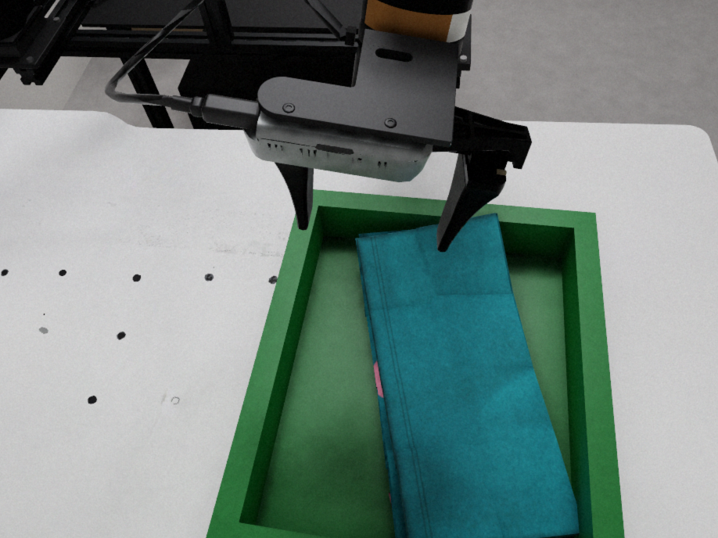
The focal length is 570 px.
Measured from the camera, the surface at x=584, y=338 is 49.9cm away.
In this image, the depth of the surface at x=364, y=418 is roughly 52.4cm.
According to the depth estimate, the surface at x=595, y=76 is 188.4cm from the camera.
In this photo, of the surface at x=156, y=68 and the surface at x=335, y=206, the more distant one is the surface at x=156, y=68.
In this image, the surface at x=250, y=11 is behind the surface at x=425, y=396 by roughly 37.5cm.
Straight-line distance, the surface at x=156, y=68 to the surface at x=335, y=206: 173.6cm.
